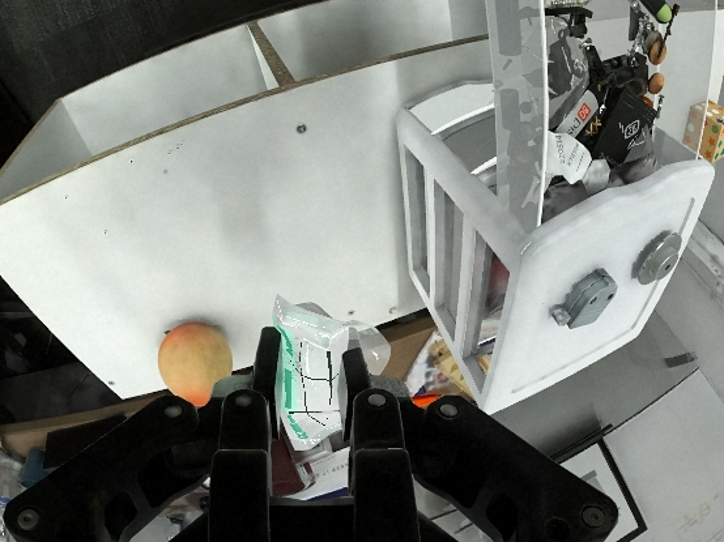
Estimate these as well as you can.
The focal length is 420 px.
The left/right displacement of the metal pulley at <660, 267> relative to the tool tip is 228 mm to the right.
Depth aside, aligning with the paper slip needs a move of 131 mm to the right and 63 mm up.
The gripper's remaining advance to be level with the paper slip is 63 mm.
